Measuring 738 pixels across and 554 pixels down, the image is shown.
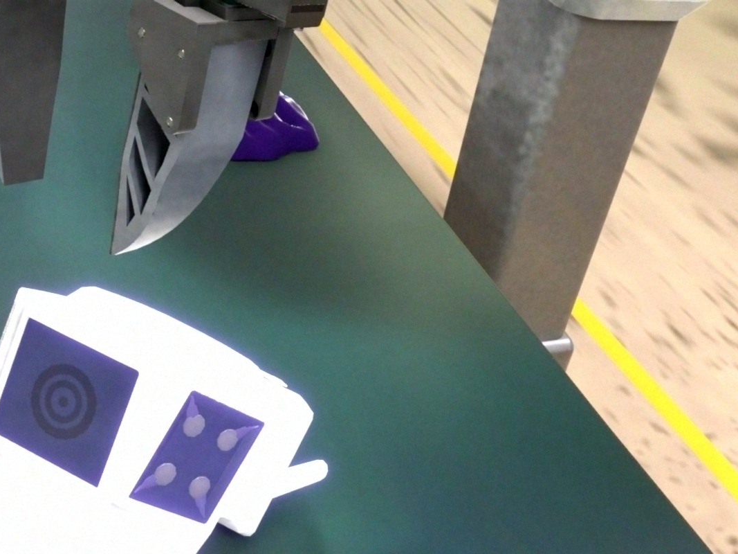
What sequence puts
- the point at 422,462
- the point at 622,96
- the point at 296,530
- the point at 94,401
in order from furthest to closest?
the point at 622,96
the point at 422,462
the point at 296,530
the point at 94,401

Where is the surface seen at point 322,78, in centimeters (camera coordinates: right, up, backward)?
(-4.3, 18.4, -92.0)

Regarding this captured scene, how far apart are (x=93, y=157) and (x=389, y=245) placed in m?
0.23

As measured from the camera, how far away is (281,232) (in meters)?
0.70

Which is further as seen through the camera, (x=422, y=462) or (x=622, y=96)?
(x=622, y=96)

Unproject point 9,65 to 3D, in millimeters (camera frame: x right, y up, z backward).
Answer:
(-116, 68, -320)

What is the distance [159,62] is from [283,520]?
0.950 feet

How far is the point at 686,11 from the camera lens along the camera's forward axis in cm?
67.9

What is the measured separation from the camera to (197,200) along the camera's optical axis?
305 mm

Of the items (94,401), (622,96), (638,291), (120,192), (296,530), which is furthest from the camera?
(638,291)

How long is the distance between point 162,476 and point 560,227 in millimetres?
508

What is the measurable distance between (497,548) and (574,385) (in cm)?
15.0

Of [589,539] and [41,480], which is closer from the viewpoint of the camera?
[41,480]

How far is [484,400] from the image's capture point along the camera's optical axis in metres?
0.59

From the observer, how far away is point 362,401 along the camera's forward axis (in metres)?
0.57

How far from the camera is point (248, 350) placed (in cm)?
59.0

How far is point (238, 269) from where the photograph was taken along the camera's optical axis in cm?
65.5

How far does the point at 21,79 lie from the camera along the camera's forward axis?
326 mm

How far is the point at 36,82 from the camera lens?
0.33 metres

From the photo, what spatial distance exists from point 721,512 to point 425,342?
1.18 m

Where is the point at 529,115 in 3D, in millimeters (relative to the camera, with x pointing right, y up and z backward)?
(117, 117, -721)

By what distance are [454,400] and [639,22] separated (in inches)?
11.99

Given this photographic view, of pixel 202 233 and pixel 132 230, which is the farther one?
pixel 202 233
